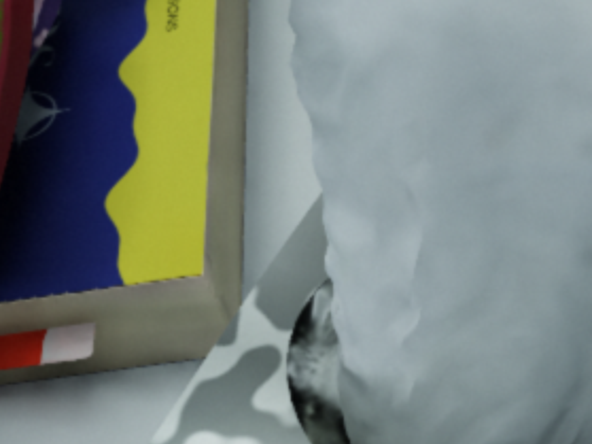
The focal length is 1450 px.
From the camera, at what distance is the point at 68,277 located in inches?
16.44

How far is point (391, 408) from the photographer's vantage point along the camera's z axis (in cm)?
24.3

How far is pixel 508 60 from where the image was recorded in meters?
0.187

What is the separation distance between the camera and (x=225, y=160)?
46.2 cm

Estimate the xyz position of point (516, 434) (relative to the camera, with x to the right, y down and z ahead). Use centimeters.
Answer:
(3.7, 3.6, 24.3)

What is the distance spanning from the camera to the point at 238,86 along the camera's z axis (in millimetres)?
500

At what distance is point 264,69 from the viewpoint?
520 mm

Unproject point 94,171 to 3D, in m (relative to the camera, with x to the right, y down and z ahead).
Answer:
(-0.061, -0.015, 0.442)

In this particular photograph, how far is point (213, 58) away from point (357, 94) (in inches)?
10.74

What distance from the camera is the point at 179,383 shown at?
1.456ft

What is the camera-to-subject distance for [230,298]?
44.0 cm

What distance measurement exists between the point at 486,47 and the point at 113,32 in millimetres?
308

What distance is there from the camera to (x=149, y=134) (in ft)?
1.465

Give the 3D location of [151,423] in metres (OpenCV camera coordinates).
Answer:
(-0.043, 0.060, 0.437)
